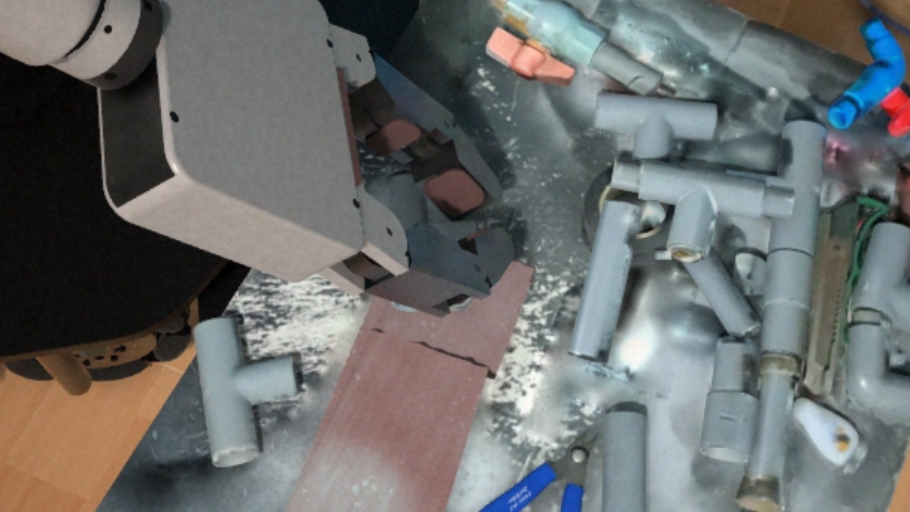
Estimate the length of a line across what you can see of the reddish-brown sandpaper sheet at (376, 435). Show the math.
Actual size ≈ 8.8 cm
Edges: (323, 416), (459, 466)
Size in pixels = √((459 − 323)² + (466 − 416)²) = 145 px
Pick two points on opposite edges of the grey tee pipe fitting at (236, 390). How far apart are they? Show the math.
Actual size ≈ 5.6 cm
Edges: (203, 395), (298, 381)
Size in pixels = √((298 − 203)² + (395 − 381)²) = 96 px
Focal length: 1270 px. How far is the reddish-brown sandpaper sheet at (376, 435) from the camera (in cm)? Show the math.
Depth = focal length × actual size / size in pixels = 1270 × 8.8 / 145 = 77.1 cm
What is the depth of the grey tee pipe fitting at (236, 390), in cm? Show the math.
Depth = focal length × actual size / size in pixels = 1270 × 5.6 / 96 = 74.1 cm
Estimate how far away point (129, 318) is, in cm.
83.1
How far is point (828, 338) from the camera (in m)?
0.799
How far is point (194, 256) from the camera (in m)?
0.854
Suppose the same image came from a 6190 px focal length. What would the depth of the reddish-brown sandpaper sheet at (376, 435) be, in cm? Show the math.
Depth = focal length × actual size / size in pixels = 6190 × 8.8 / 145 = 375.7 cm
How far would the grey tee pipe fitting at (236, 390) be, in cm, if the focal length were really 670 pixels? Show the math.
Depth = focal length × actual size / size in pixels = 670 × 5.6 / 96 = 39.1 cm
